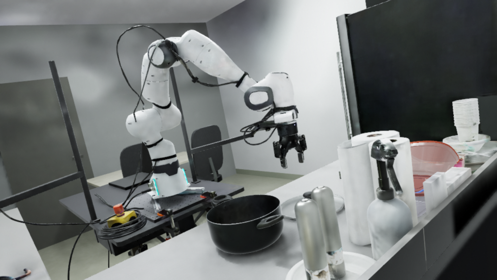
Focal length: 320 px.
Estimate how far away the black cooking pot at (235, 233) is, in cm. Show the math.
Actual size ~ 23.4 cm
Opposite edges: (207, 224), (283, 223)
Apparent size = sqrt((283 - 207)**2 + (224 - 223)**2) = 76 px
Distance = focal length * actual size / apparent size = 320 * 23.4 / 76 = 98.5 cm
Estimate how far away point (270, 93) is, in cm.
112.9
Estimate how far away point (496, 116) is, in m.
1.298
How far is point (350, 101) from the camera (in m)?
1.789
